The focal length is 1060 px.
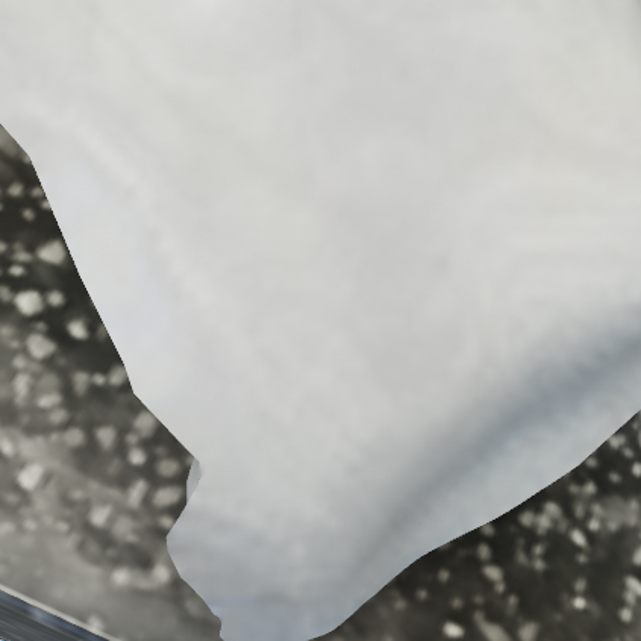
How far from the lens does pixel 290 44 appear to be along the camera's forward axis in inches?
2.53

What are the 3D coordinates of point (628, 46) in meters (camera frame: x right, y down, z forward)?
(0.024, -0.022, 0.080)

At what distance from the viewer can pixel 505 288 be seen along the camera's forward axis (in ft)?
0.23

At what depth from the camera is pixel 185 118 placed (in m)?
0.06

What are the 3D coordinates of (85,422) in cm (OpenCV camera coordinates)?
(-2.5, 1.1, 12.0)

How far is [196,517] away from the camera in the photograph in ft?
0.23

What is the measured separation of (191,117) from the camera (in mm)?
61

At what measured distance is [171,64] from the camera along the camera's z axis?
6.2 cm

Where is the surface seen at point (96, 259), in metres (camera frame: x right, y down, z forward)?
(-0.012, -0.004, 0.061)

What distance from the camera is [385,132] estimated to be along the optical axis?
0.221 ft

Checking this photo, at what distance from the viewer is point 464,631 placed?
0.12 metres

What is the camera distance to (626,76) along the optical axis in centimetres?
7.8
